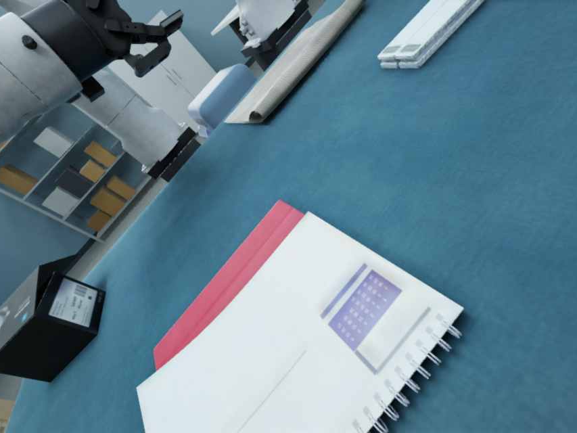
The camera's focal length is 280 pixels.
please estimate depth for the black box located at (44, 329)
Reply in plain English.
The range from the camera to the black box located at (44, 329) is 37.8 centimeters.

How much distance lies between the grey placemat located at (325, 34) and the spot at (158, 304), point to point? Reply in plain English.
A string stretched from the grey placemat located at (325, 34) to the spot at (158, 304) would measure 51.0 centimeters.

Based on this photo, what's the distance between the white folded stand located at (417, 39) and the black box located at (44, 329)? Reply in plain English.
In the real scene, the white folded stand located at (417, 39) and the black box located at (44, 329) are separated by 59.6 centimeters, point to point.

How far would I have to move to get from the spot at (565, 240) to the spot at (508, 287) in a straight line? Reply in plain English.
The distance separating the spot at (565, 240) and the spot at (508, 287) is roughly 3.7 centimeters.

Give the depth of the spot at (158, 304) relative to the camera. Reply in plain English.
From the look of it, the spot at (158, 304) is 35.7 centimeters from the camera.

Which is closer to where the photo was taken from, the grey placemat located at (325, 34) or the white folded stand located at (417, 39)? Reply in plain English.
Of the grey placemat located at (325, 34) and the white folded stand located at (417, 39), the camera is closer to the white folded stand.

From the camera, how far is the spot at (508, 287)? Reply in plain English.
The spot at (508, 287) sits 14.6 centimeters from the camera.

Does the spot at (565, 240) appear deeper in the image than the spot at (305, 76)? Return a boolean.
false

